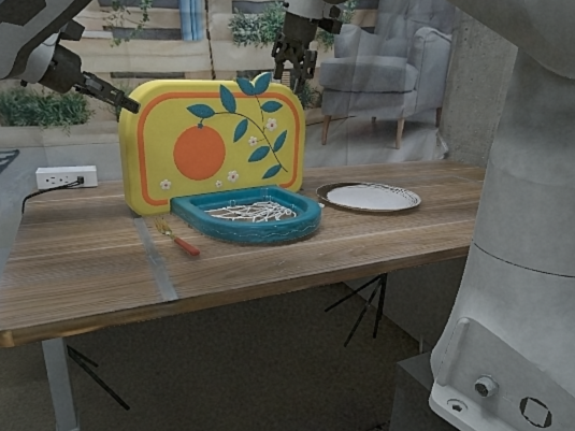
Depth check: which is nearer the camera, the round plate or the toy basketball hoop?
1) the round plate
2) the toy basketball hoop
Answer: 2
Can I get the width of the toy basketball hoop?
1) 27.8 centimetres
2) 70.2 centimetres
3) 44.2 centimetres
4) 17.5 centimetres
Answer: 3
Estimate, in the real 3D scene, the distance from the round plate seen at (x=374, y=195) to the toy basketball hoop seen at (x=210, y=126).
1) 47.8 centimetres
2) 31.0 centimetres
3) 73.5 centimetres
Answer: 1
